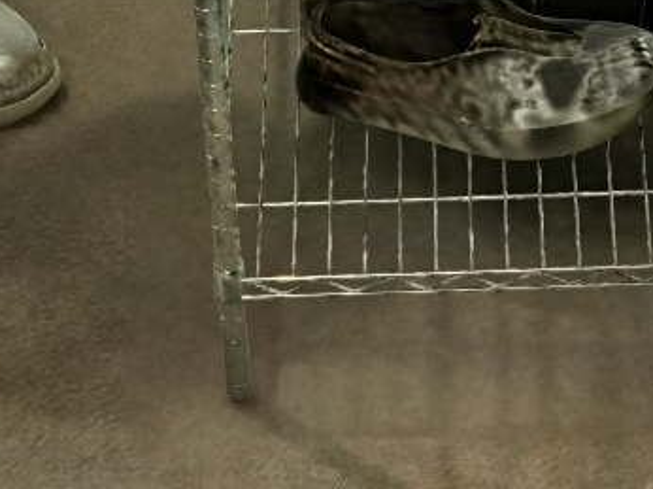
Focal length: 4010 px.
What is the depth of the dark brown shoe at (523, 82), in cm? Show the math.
Real span ≈ 30.2 cm
Edges: (307, 36), (648, 110)
Span in the image = sqrt((648 - 307)^2 + (110 - 36)^2) = 349 px
Depth = focal length * real span / span in the image = 4010 * 30.2 / 349 = 347.0 cm
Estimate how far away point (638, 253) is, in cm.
357.5
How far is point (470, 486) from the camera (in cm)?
334.9
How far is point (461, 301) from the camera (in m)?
3.533
